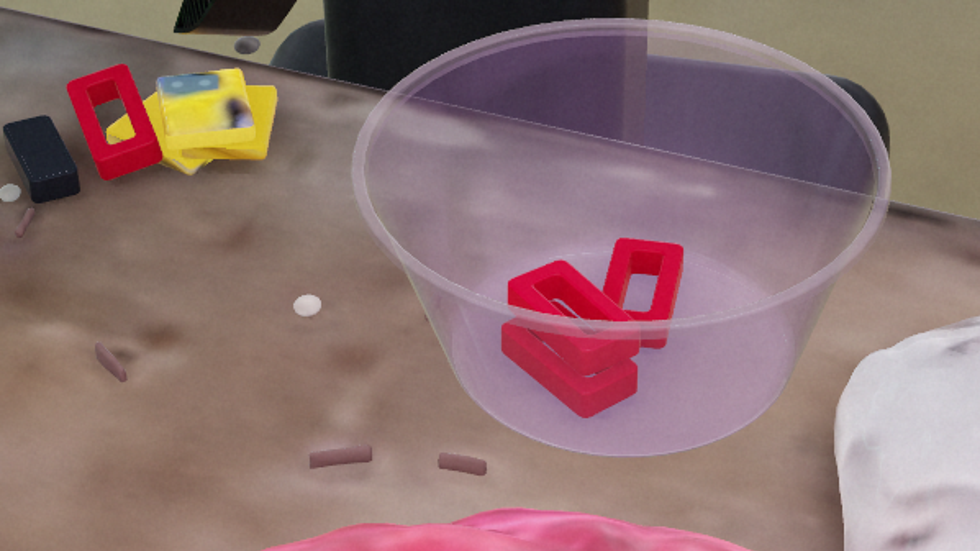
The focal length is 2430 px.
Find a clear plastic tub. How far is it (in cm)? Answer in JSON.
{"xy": [676, 146], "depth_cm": 83.4}
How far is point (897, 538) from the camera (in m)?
0.694
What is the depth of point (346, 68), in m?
1.419
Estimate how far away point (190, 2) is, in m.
0.765
